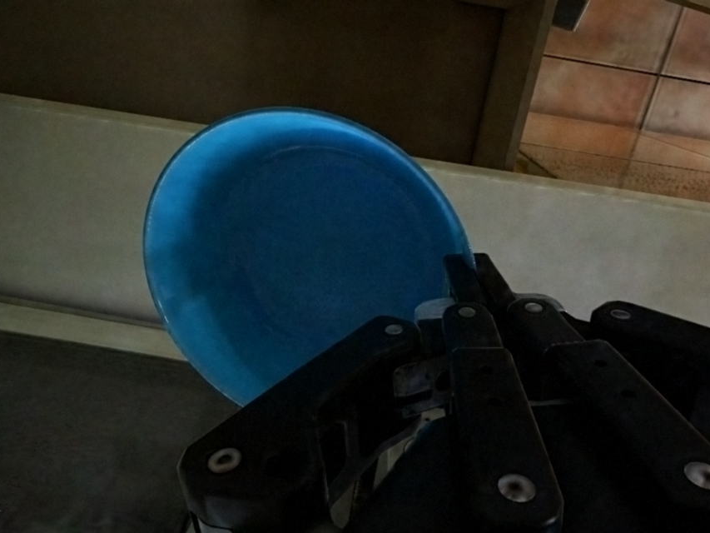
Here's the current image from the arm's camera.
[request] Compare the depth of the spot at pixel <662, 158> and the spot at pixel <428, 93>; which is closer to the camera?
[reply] The spot at pixel <428, 93>.
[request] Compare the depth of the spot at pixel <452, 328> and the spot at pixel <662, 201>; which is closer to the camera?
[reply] The spot at pixel <452, 328>.
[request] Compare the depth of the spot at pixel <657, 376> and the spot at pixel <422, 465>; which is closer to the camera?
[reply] The spot at pixel <422, 465>.
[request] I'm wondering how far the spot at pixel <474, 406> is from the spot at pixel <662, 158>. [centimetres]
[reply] 76 cm.
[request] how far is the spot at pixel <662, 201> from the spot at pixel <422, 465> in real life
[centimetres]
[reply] 41 cm.
